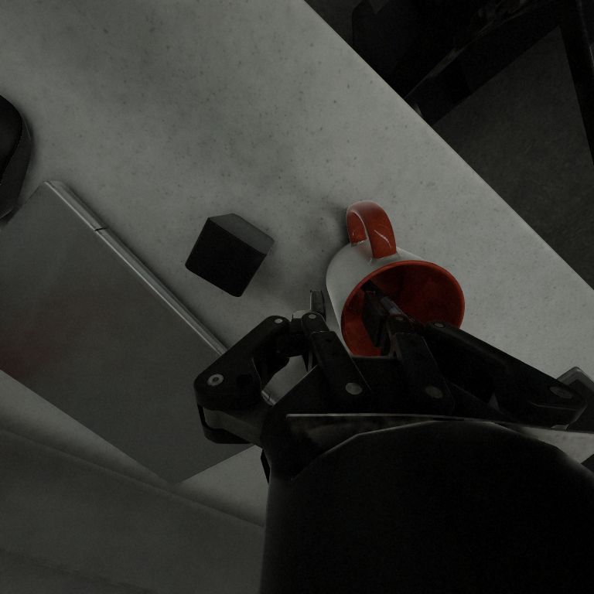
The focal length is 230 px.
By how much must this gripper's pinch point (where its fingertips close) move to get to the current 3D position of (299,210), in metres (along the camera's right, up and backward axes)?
(-0.031, 0.088, -0.048)

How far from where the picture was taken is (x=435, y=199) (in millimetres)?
216

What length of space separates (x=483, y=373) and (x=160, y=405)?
0.334 meters

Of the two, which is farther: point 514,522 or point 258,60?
point 258,60

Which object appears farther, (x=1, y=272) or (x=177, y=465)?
(x=177, y=465)

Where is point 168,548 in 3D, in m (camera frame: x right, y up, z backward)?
(-0.194, -0.381, -0.348)

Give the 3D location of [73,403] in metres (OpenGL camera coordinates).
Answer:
(-0.283, -0.135, -0.291)

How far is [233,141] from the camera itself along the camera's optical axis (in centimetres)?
20.0

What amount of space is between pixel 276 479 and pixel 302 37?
0.268 meters

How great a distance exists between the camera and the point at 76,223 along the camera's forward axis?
207 mm

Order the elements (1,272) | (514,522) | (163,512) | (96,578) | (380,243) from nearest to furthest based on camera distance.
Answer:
(514,522) → (380,243) → (1,272) → (96,578) → (163,512)

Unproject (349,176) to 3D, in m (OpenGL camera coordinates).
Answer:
(0.048, 0.109, -0.209)

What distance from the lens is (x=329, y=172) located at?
208 millimetres

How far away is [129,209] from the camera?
0.222 m

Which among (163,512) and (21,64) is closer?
(21,64)

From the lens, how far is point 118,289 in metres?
0.231

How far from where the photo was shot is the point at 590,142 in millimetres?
252

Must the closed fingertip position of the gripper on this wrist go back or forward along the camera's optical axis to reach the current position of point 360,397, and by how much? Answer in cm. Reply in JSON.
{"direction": "back", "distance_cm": 10.2}

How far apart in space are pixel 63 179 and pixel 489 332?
469mm

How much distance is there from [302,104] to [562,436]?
240 mm

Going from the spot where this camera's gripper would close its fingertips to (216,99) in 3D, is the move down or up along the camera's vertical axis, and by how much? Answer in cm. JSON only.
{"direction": "up", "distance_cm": 16.7}

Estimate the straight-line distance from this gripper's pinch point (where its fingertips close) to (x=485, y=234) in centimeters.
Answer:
17.6

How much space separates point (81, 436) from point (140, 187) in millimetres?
379

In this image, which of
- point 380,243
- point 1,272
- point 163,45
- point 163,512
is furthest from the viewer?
point 163,512

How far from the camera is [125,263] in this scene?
0.221 metres

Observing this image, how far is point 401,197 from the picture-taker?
21.6 cm

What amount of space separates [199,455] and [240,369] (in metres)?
0.334
